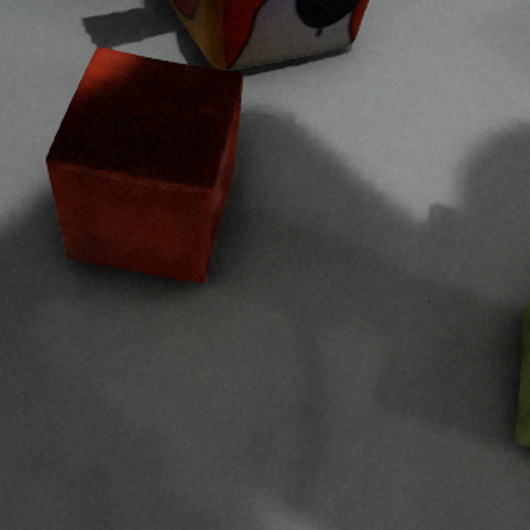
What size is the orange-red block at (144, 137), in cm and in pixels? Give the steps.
Real size ≈ 7.6 cm
Edges: (121, 268), (159, 59)
Apparent size = √((159 − 121)² + (268 − 59)²) = 212 px
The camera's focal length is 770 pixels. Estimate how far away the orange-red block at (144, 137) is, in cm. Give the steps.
Depth = focal length × real size / apparent size = 770 × 7.6 / 212 = 27.6 cm
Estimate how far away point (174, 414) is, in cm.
24.5
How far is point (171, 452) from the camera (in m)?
0.237
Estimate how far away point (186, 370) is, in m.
0.256
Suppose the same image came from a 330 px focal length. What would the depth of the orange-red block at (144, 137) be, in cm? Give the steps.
Depth = focal length × real size / apparent size = 330 × 7.6 / 212 = 11.8 cm
